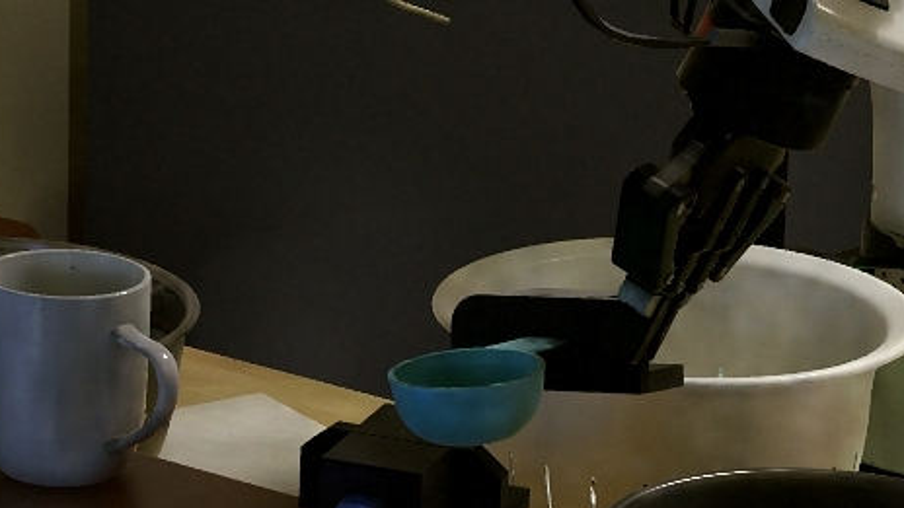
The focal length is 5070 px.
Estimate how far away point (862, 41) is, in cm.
220.6
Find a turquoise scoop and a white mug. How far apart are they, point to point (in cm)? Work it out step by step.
Turquoise scoop: pixel (503, 384), depth ≈ 226.3 cm
White mug: pixel (53, 351), depth ≈ 239.3 cm
Offset across the image ≈ 21.3 cm
Depth offset = 239.3 - 226.3 = 13.0 cm
Distance = sqrt(offset across the image^2 + depth offset^2) = sqrt(21.3^2 + 13.0^2) = 25.0 cm
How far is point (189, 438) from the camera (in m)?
2.995
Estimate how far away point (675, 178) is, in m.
2.270
